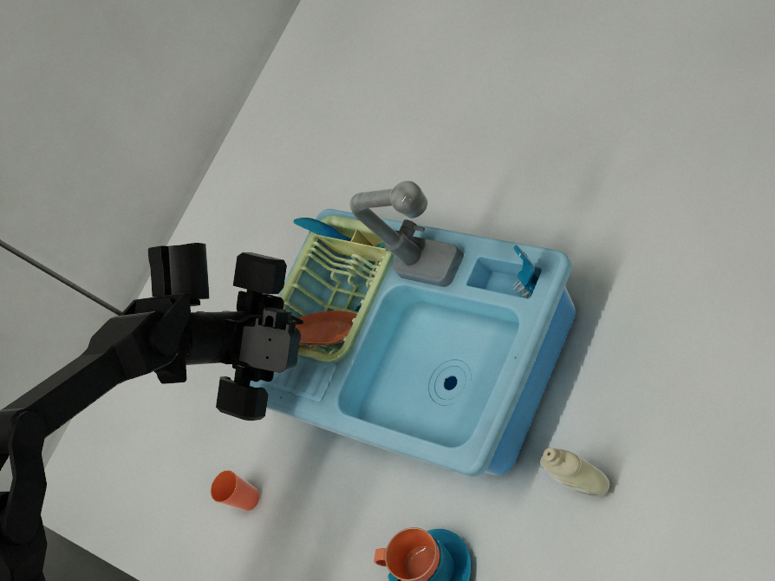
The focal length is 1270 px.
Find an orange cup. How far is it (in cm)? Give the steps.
Location: (242, 493)
Edge pixels: (212, 482), (259, 498)
Size in the image = sqrt((259 - 212)**2 + (498 - 482)**2) = 50 px
True size ~ 6.2 cm
Distance from the camera = focal length * true size / size in the image = 1270 * 6.2 / 50 = 157.5 cm
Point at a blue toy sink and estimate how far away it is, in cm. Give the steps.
Location: (394, 384)
Edge pixels: (364, 442), (449, 230)
Size in the image = sqrt((449 - 364)**2 + (442 - 230)**2) = 228 px
True size ~ 26.9 cm
Distance from the camera = focal length * true size / size in the image = 1270 * 26.9 / 228 = 149.8 cm
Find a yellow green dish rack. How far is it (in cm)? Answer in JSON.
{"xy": [360, 242], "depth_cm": 158.8}
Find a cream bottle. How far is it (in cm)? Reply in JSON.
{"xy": [581, 469], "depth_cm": 131.0}
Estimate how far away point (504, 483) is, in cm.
142.2
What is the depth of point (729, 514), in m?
1.269
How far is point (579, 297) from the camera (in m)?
1.486
